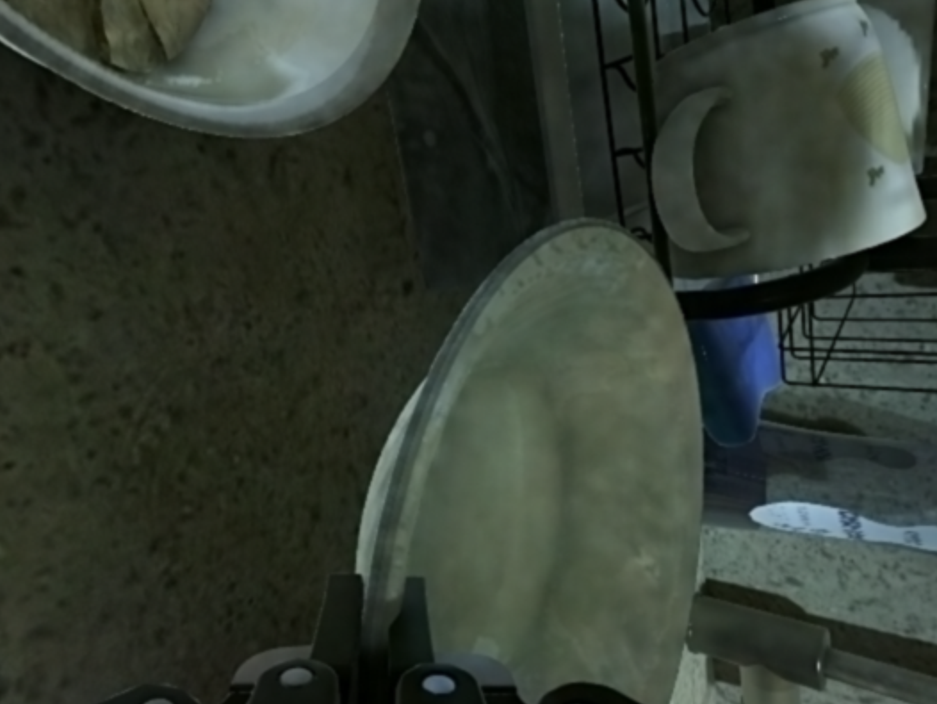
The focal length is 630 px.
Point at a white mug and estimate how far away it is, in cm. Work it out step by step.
Pixel: (825, 123)
Edges: (741, 19), (804, 265)
Span in the image = √((804 - 741)² + (265 - 19)²) = 254 px
Actual span ≈ 10.2 cm
Depth = focal length · actual span / span in the image = 630 · 10.2 / 254 = 25.3 cm
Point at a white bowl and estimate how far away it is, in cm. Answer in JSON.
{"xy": [273, 20], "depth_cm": 18.5}
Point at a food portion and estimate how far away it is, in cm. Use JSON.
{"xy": [134, 47], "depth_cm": 16.5}
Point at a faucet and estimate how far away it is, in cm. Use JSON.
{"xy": [845, 671], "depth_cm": 51.1}
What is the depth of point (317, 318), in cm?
24.0
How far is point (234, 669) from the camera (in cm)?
21.6
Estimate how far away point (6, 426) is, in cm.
16.3
